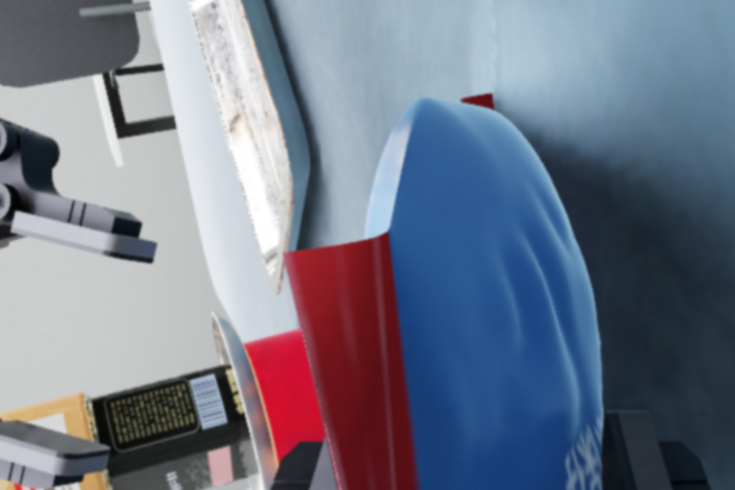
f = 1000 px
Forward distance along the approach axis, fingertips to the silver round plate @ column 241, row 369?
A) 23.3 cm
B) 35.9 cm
B
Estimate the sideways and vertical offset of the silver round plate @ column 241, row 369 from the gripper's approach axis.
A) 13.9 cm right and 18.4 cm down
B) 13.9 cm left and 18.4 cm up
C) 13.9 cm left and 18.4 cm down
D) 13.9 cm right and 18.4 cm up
C
